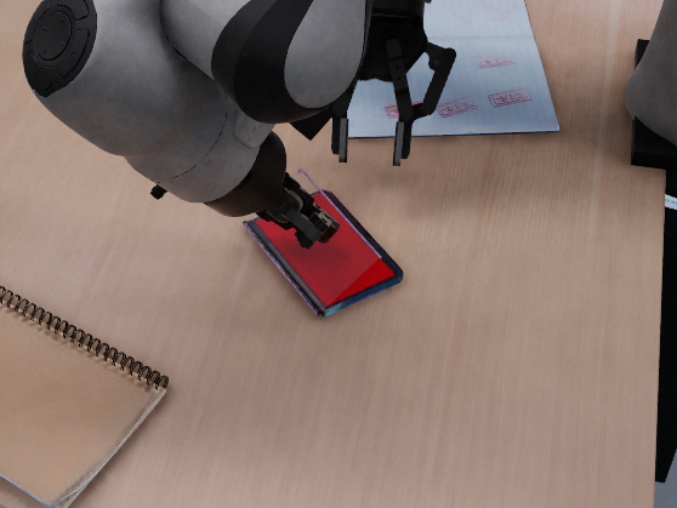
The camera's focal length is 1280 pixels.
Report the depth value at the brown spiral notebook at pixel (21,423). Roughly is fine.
96 centimeters
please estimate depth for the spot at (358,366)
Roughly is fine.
101 centimeters
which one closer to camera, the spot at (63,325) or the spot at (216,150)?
The spot at (216,150)
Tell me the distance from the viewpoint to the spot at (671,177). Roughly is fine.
120 centimeters
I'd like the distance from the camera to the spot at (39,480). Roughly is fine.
91 centimeters
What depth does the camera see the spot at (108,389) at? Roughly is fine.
98 centimeters
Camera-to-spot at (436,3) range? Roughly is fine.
134 centimeters
